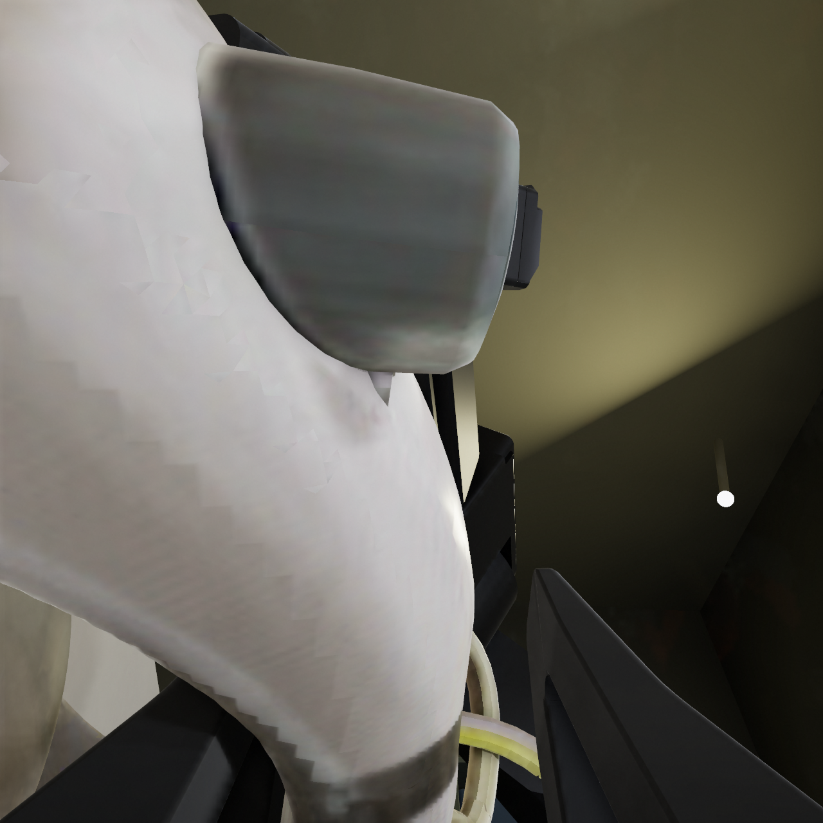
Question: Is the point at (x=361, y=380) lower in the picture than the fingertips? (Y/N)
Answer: N.

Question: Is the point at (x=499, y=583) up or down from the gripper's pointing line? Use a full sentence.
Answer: For pointing at the point at (x=499, y=583), the required vertical shift in the end effector's frame is down.

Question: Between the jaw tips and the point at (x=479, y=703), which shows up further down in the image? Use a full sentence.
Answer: In the image, the point at (x=479, y=703) appears further down.

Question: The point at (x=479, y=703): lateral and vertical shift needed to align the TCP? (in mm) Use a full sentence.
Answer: To face the point at (x=479, y=703) head-on, the hand should translate 16 mm right and 74 mm down.

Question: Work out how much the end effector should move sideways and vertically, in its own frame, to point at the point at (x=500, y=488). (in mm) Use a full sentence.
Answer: The alignment correction needed for the point at (x=500, y=488) in the tool frame is 55 mm right and 194 mm down.

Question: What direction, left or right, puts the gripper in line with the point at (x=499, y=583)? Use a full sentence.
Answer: From the hand's current position, the point at (x=499, y=583) is to the right.

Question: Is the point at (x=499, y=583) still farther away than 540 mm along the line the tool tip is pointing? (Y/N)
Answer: N

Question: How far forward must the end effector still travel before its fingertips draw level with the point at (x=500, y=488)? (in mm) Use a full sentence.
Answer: Moving straight along its axis, the tool tip reaches the level of the point at (x=500, y=488) after 284 mm.

